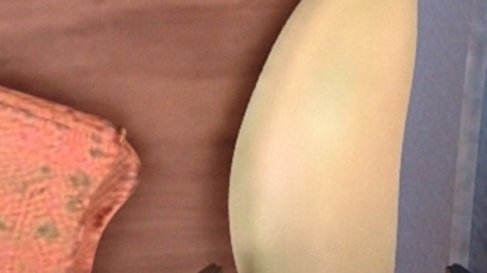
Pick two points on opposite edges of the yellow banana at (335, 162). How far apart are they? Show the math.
Real size ≈ 3.1 cm
Opposite edges: (234, 156), (400, 167)
Apparent size = √((400 - 234)² + (167 - 156)²) = 166 px
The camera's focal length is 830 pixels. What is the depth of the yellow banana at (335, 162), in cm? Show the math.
Depth = focal length × real size / apparent size = 830 × 3.1 / 166 = 15.5 cm
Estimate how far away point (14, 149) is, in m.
0.152
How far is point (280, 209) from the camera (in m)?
0.148
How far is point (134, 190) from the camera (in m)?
0.167
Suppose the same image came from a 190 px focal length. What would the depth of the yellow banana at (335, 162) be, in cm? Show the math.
Depth = focal length × real size / apparent size = 190 × 3.1 / 166 = 3.5 cm
